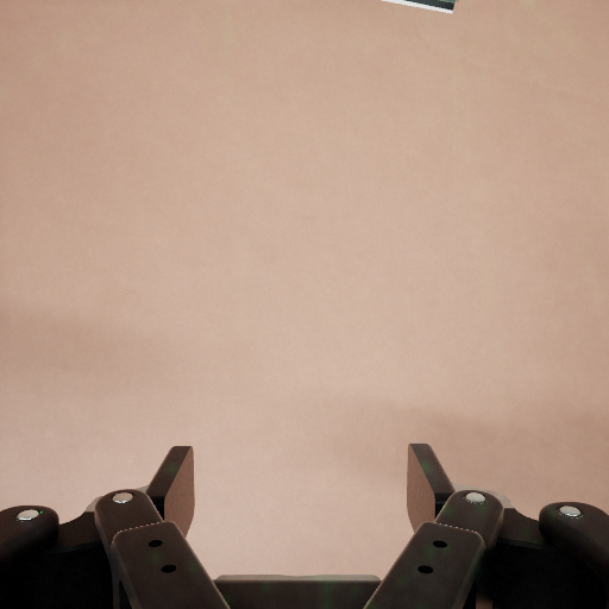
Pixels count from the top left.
Q: Assess if the spot at pixel (20, 145) is at a larger distance from the camera than the spot at pixel (434, 572).
A: yes
Q: Assess if the spot at pixel (175, 542) is at a larger distance from the camera than the spot at pixel (346, 124).
A: no
Q: Give me the depth of the spot at pixel (311, 41).
A: 391 mm
